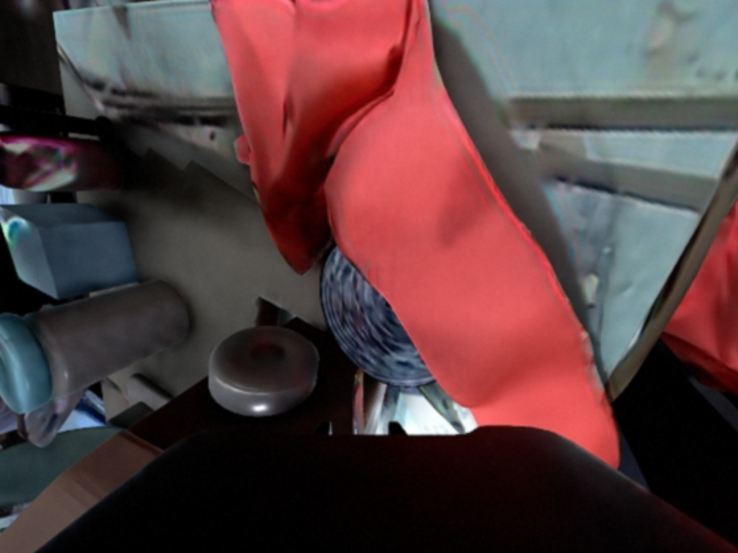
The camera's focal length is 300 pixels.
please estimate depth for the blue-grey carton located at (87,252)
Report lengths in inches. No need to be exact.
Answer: 11 inches.
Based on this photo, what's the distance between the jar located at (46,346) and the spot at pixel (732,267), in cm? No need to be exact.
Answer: 66 centimetres.
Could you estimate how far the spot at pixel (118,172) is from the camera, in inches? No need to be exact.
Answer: 11 inches.
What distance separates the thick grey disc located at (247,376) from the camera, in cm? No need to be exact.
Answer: 17 centimetres.
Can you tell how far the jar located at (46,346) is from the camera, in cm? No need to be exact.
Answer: 21 centimetres.
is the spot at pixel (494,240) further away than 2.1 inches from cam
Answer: Yes.
